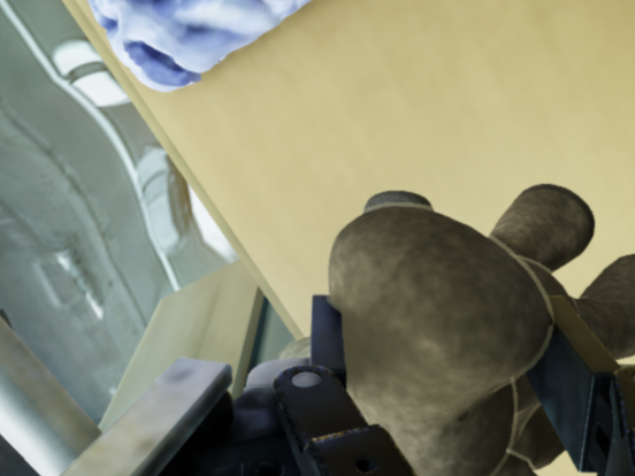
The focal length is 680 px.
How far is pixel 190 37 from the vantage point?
0.412 meters

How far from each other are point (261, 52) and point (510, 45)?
16.2cm

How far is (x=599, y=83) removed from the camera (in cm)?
45.0

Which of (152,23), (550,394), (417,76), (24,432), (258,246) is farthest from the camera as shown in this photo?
(258,246)

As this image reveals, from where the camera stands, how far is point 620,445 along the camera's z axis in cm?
10.4

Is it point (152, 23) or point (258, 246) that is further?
point (258, 246)

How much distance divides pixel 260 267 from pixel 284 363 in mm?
385

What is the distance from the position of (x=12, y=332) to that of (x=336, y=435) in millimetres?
312

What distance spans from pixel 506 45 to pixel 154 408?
15.69 inches

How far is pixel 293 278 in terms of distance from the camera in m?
0.522

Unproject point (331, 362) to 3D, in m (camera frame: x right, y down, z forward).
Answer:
(0.003, 0.024, 0.130)

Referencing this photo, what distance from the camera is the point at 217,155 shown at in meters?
0.482

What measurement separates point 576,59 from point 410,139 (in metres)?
0.119

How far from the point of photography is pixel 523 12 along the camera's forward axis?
433mm

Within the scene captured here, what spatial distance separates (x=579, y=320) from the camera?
0.487 feet

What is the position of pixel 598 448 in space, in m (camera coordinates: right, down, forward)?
(0.052, 0.039, 0.127)

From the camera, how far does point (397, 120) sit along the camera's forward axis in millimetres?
466

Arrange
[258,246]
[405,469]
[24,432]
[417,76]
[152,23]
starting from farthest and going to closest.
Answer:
[258,246] → [417,76] → [152,23] → [24,432] → [405,469]

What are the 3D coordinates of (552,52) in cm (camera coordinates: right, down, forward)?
(15.3, -12.1, 44.3)

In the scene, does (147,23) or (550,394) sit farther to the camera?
(147,23)

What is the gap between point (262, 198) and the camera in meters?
0.494

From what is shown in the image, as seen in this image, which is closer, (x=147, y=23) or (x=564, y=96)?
(x=147, y=23)

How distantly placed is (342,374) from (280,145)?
1.190 ft
